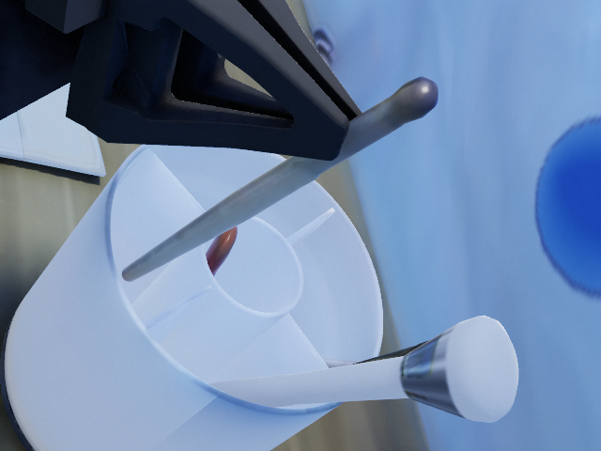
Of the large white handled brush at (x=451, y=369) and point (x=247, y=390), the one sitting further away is point (x=247, y=390).
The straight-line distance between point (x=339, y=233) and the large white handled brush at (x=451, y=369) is 12.9 cm.
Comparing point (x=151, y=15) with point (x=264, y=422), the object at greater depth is point (x=264, y=422).
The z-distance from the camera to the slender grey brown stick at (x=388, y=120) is 30.7 cm.
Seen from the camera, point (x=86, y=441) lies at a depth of 40.9 cm.
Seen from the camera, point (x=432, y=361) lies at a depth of 34.4 cm.
